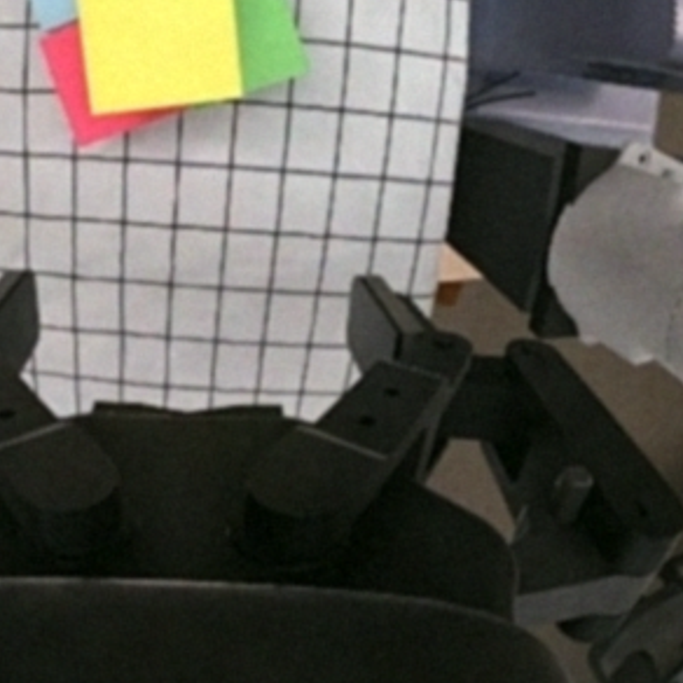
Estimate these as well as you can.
### distance from camera to the point at (272, 118)? Round it.
The image puts the point at (272, 118) at a depth of 36 cm.

### If I'm looking through this camera, how far away is the yellow cube at (136, 33)? Round it.
The camera is separated from the yellow cube at (136, 33) by 20 cm.

### Estimate the distance from the camera to the point at (94, 337). Round it.
The distance from the camera to the point at (94, 337) is 42 cm.

### How far is it from the yellow cube at (136, 33) over to the point at (485, 401)? Round it.
The segment joining the yellow cube at (136, 33) and the point at (485, 401) has a length of 21 cm.

### How far is the point at (272, 118) from the point at (653, 157)? Round it.
Measured in 3D, the distance from the point at (272, 118) to the point at (653, 157) is 34 cm.

### dist the point at (153, 438) to the point at (270, 1)? Round it.
The distance separating the point at (153, 438) and the point at (270, 1) is roughly 28 cm.

### Camera-to-point at (214, 253) range? Round it.
From where the picture was taken, the point at (214, 253) is about 40 cm away.

